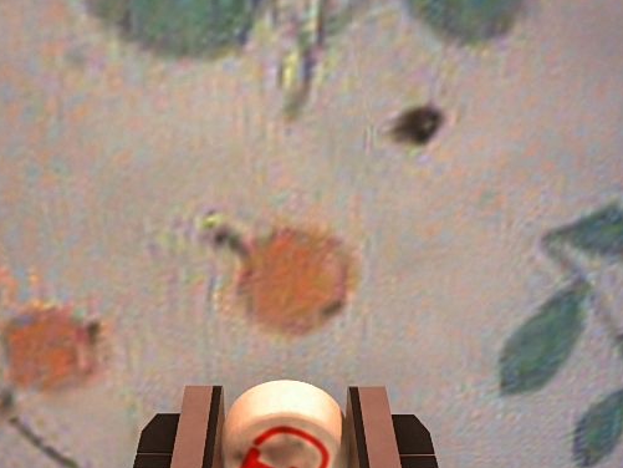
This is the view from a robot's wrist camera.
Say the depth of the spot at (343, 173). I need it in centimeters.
16.9

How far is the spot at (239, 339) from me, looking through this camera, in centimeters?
18.4

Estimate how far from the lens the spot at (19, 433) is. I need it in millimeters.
193

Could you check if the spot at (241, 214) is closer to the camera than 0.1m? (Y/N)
N

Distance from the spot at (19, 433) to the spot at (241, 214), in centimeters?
7.3

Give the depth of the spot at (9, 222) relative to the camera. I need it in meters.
0.171

